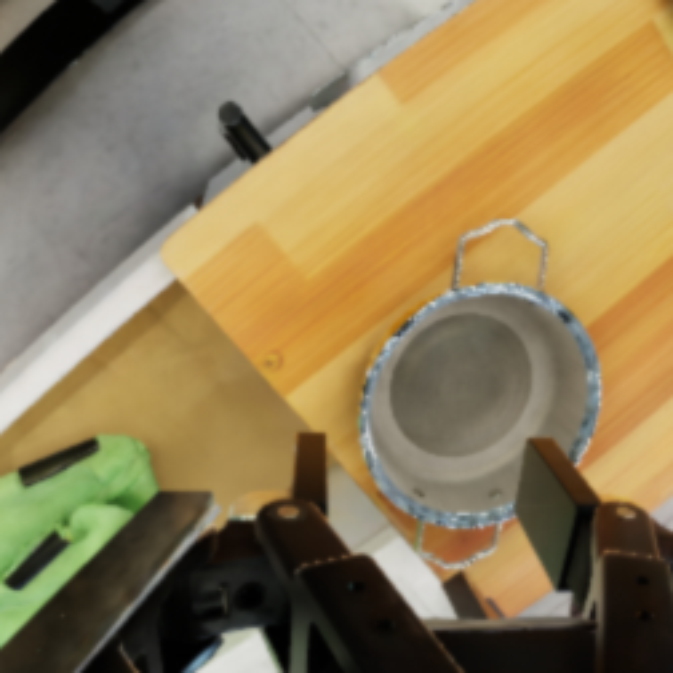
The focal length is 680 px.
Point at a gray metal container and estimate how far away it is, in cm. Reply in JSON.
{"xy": [431, 401], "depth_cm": 27.3}
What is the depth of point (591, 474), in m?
0.294
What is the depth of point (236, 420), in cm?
36.7
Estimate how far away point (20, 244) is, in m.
0.785
